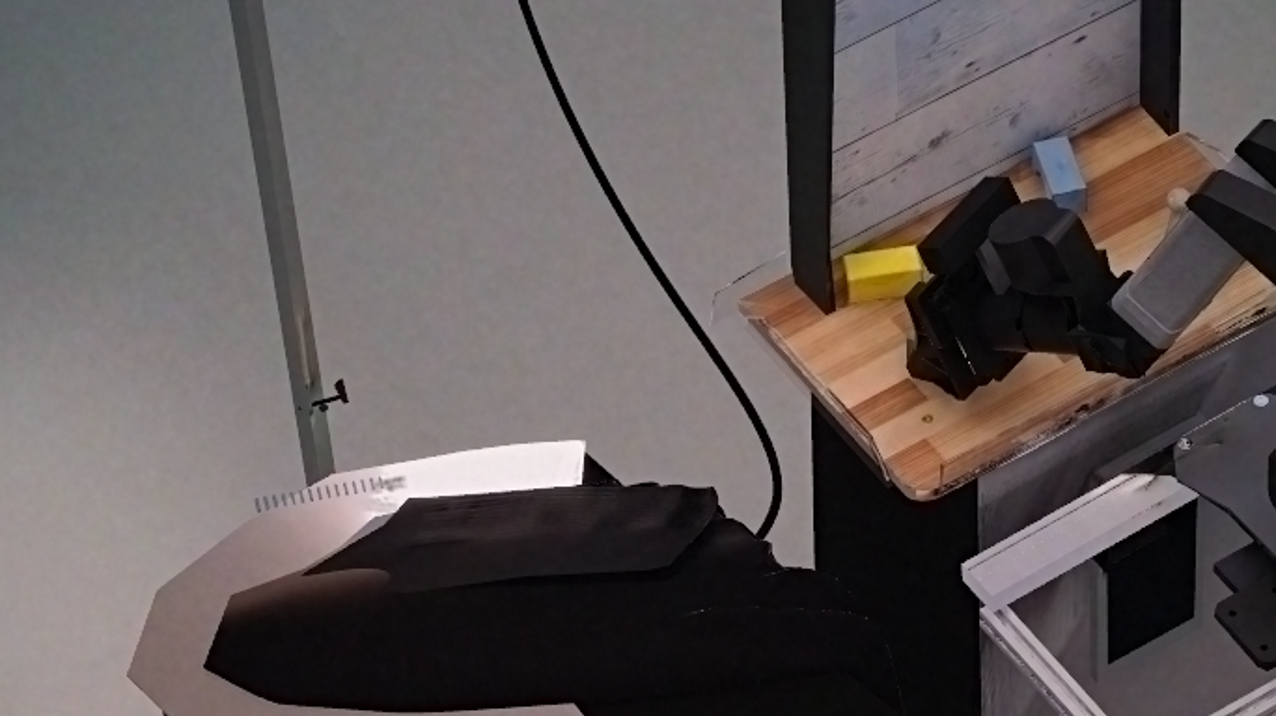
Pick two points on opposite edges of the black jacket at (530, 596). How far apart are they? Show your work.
Actual span ≈ 47.8 cm
Opposite edges: (239, 591), (856, 602)
Span in the image = √((856 - 239)² + (602 - 591)²) = 617 px
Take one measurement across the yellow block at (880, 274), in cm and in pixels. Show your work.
Actual span ≈ 6.2 cm
Opposite edges: (843, 280), (921, 268)
Span in the image = √((921 - 843)² + (280 - 268)²) = 79 px
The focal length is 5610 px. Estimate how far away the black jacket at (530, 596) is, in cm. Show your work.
Distance from the camera = focal length × actual span / span in the image = 5610 × 47.8 / 617 = 434.6 cm
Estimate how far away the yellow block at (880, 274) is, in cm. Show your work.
Distance from the camera = focal length × actual span / span in the image = 5610 × 6.2 / 79 = 440.3 cm
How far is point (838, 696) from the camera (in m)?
4.270
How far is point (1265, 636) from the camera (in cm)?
422.4
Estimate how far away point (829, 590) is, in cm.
430.0
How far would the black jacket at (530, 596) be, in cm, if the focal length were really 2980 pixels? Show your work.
Distance from the camera = focal length × actual span / span in the image = 2980 × 47.8 / 617 = 230.9 cm
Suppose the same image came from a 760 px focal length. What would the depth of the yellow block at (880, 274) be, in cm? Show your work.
Distance from the camera = focal length × actual span / span in the image = 760 × 6.2 / 79 = 59.6 cm
